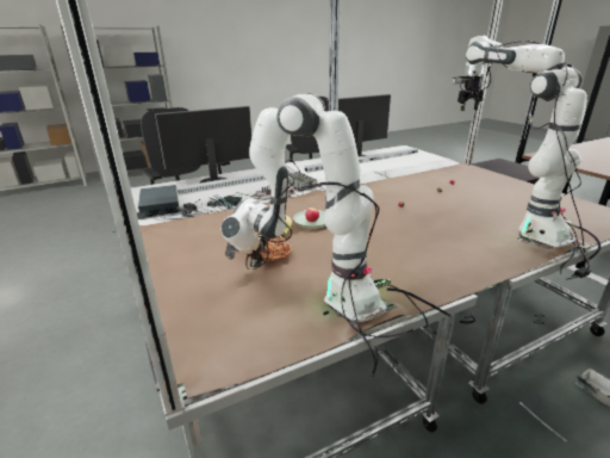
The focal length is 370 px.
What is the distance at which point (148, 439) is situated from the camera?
167.0 cm

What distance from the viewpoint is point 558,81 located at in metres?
1.482

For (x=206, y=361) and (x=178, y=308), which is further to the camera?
(x=178, y=308)

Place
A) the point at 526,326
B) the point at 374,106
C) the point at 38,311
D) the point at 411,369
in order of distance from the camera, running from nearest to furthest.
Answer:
the point at 411,369 < the point at 526,326 < the point at 38,311 < the point at 374,106

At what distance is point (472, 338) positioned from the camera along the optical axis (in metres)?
2.221

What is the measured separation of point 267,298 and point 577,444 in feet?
4.969

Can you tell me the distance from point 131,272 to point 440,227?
1.533 m

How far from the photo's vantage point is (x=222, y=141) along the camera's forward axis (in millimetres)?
2491

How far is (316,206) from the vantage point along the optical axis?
2.133 m

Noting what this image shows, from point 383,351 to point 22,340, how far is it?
6.987ft

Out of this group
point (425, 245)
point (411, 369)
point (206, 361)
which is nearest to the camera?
point (206, 361)

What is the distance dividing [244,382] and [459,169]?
229.5 centimetres

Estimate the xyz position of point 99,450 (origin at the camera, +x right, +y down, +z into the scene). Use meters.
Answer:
(-0.897, 0.965, 1.628)

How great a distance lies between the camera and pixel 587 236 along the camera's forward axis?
1.769 meters

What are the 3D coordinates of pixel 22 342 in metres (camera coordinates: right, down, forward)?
(-1.690, 0.679, 2.228)

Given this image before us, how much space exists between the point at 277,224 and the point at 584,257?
135.6cm

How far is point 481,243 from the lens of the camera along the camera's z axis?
171.8 centimetres

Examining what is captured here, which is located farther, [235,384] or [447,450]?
[447,450]

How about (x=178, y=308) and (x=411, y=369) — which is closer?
(x=178, y=308)

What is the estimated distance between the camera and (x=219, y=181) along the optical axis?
2459mm

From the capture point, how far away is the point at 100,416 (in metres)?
1.776

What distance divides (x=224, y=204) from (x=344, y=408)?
1269 millimetres

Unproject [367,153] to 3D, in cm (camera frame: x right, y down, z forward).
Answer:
(54.0, -65.3, 321.8)
